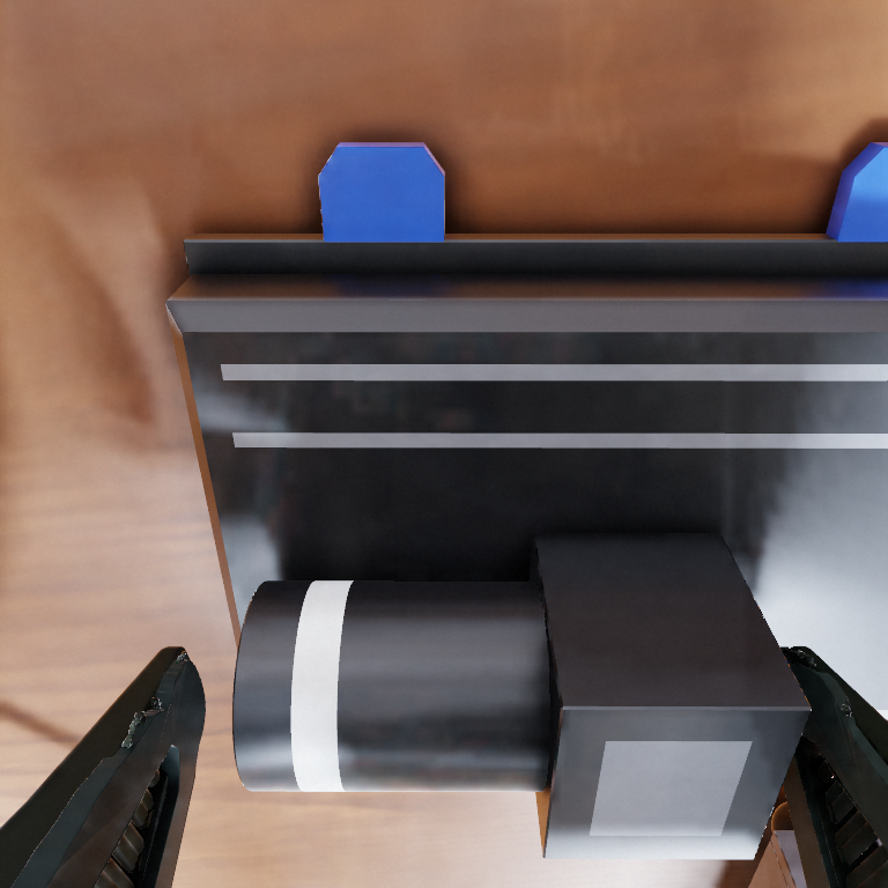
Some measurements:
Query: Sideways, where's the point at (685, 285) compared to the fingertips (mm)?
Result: 27mm to the right
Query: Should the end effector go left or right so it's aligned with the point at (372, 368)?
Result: left
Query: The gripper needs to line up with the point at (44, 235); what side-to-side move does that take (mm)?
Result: 70mm to the left
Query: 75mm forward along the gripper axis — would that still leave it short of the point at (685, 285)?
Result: no
